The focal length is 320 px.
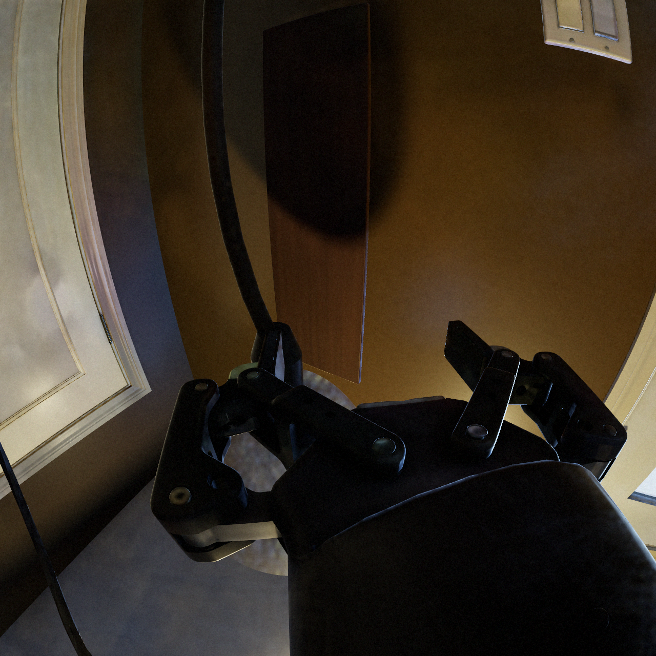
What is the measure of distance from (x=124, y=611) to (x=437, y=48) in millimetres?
1539

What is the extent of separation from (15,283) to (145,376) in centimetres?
50.6

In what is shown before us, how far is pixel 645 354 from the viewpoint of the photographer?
29.1 centimetres

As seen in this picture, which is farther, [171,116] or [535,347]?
[171,116]

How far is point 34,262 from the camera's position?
548mm

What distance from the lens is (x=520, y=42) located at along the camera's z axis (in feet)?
0.761

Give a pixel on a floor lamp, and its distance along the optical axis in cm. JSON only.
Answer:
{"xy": [213, 10], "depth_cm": 14.7}

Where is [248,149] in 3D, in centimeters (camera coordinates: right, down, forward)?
(-15.0, -33.7, 53.4)

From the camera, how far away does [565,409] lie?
0.318ft

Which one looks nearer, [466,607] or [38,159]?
[466,607]

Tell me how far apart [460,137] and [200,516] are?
17.76 inches

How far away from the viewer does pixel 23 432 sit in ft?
1.889

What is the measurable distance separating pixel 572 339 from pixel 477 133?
309mm

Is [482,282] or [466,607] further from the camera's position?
[482,282]

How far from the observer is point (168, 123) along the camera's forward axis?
0.615 metres

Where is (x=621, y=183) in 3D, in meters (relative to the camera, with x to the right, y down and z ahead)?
(0.355, -0.174, 0.247)

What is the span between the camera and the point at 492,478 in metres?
0.040

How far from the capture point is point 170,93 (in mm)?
568
